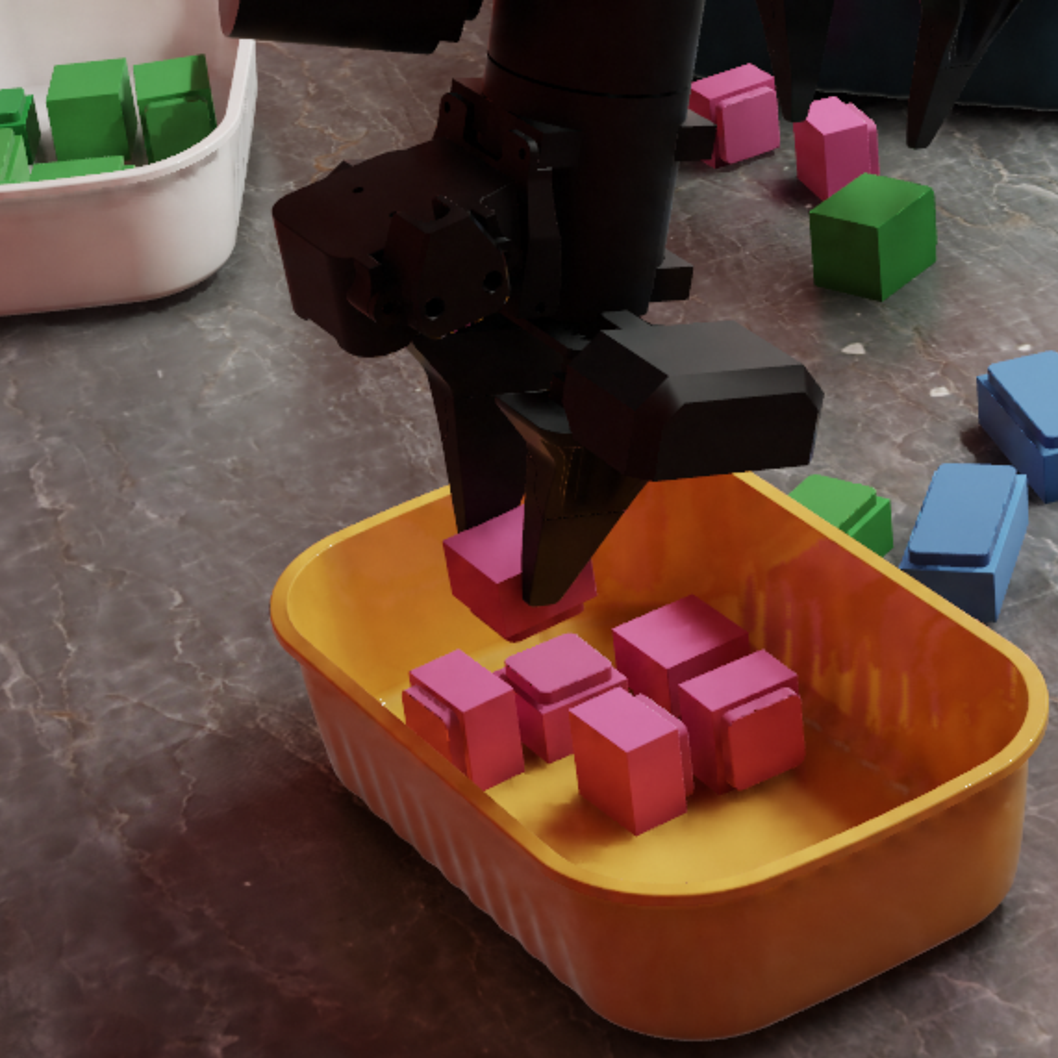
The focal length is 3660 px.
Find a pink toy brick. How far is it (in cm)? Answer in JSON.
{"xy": [634, 768], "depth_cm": 110.2}
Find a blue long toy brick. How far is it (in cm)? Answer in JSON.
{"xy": [1042, 440], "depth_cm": 125.3}
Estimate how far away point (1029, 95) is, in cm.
150.6
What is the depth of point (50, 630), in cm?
126.0
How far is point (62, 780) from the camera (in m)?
1.181
